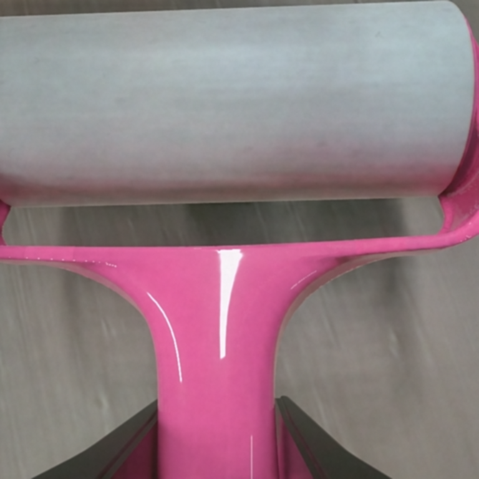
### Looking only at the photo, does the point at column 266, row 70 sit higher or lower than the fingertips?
higher

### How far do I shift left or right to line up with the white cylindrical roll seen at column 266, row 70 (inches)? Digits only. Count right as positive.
0.4

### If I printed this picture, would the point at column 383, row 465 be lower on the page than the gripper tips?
yes

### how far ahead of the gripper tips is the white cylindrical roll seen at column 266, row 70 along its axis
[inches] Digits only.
1.2

